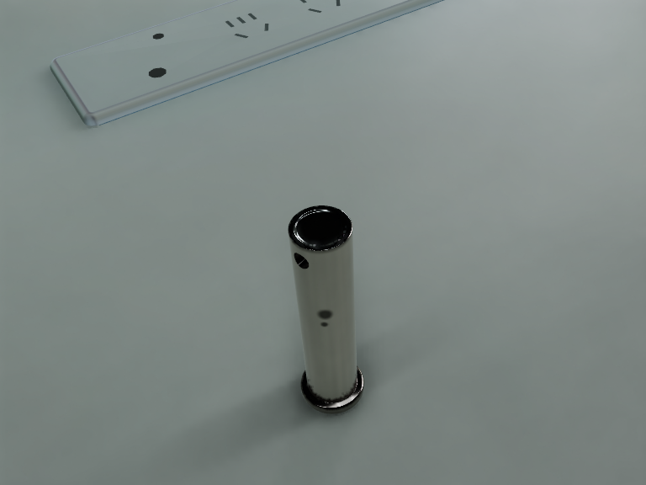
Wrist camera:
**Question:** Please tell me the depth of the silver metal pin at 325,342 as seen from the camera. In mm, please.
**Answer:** 164 mm

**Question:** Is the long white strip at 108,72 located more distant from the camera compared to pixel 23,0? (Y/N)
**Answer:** N

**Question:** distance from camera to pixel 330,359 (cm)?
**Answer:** 17.0 cm

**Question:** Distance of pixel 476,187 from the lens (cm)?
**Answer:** 24.7 cm

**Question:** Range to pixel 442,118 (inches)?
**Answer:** 10.9 in

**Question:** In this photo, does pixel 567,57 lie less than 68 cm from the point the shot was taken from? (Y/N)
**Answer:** Y

